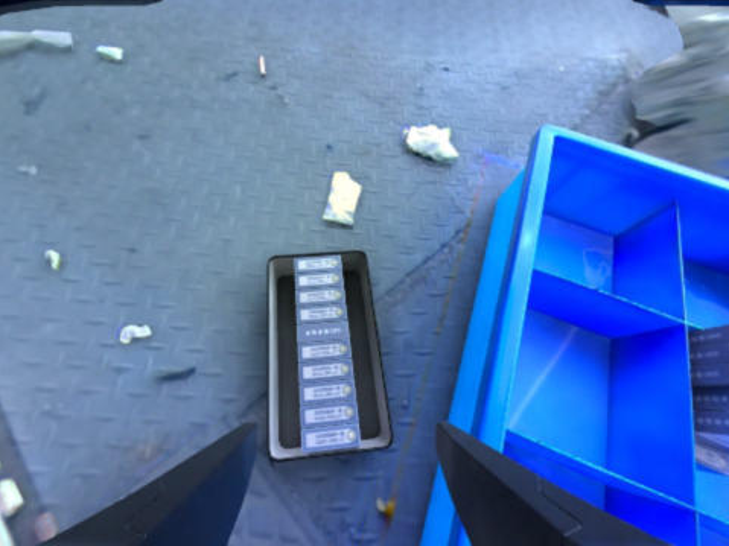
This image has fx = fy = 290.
The Euclidean distance from the gripper fingertips to the white paper scrap located at (337, 203) is 29.9 cm.
The Euclidean distance from the gripper fingertips to the crumpled white paper located at (428, 139) is 38.7 cm.
The Euclidean distance from the gripper fingertips to the small box located at (337, 414) is 14.0 cm.
The Euclidean distance from the gripper fingertips to the surface at (90, 250) is 37.0 cm.
